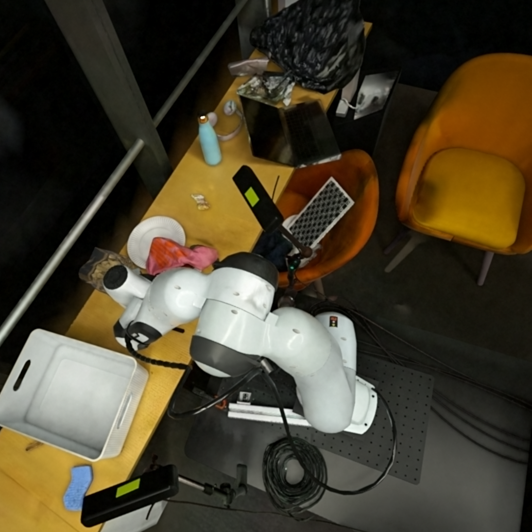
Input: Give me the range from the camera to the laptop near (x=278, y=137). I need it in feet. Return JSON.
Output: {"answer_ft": 5.5}
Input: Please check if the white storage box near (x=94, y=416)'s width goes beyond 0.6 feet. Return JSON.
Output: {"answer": true}
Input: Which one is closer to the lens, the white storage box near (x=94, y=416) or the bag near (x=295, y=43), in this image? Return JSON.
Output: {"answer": "white storage box"}
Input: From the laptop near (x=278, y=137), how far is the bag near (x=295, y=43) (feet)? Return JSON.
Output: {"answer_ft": 1.5}
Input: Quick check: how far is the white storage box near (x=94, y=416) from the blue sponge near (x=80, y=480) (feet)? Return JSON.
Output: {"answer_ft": 0.6}
